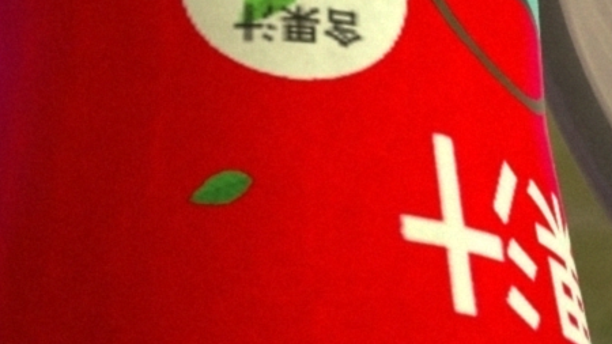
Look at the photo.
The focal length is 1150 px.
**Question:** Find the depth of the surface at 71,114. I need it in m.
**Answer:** 0.079 metres

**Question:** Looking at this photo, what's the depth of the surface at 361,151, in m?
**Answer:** 0.077 metres

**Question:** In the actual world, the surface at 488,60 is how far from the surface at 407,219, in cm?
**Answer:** 1.9 centimetres

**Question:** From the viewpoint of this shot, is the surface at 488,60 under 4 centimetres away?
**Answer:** no

